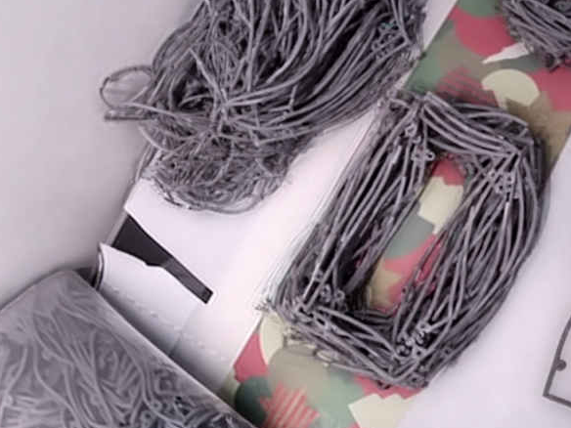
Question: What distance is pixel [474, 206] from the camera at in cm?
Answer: 24.1

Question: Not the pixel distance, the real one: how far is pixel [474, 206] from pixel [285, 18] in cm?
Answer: 15.1

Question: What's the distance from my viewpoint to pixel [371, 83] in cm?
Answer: 29.2

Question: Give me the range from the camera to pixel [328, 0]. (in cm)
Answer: 27.8

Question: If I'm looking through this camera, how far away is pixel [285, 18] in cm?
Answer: 27.7

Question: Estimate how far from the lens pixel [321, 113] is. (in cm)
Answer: 28.8

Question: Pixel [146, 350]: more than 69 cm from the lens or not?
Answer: nope

